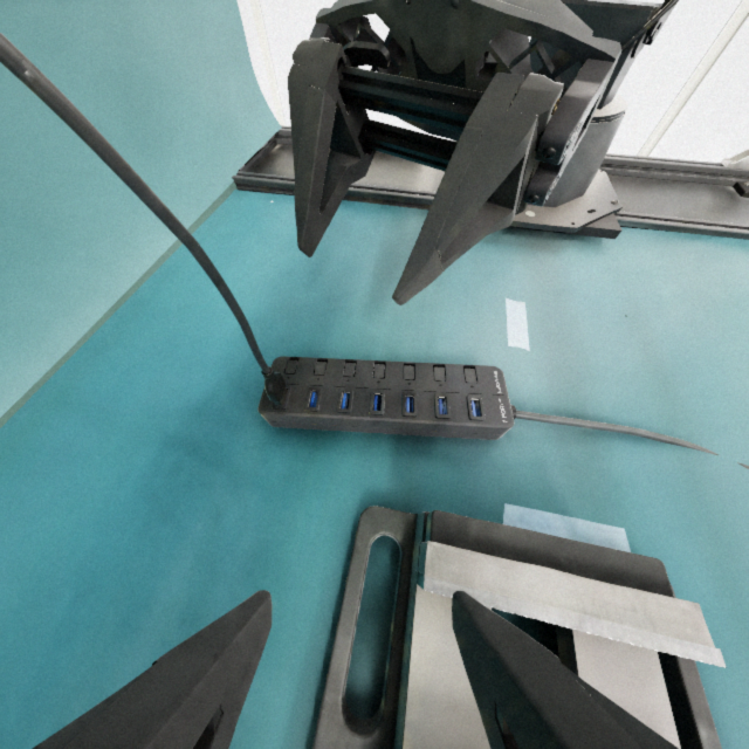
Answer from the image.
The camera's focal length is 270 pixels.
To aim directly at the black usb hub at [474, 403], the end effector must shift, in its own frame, up.
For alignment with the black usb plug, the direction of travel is left.
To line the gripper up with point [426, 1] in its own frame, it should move 2.5 cm right and 21.6 cm up.
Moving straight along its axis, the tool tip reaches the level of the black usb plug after 8.3 cm.
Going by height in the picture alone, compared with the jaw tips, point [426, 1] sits higher.
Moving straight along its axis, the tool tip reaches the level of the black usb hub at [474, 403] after 10.3 cm.
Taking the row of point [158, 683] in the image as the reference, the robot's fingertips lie above it.
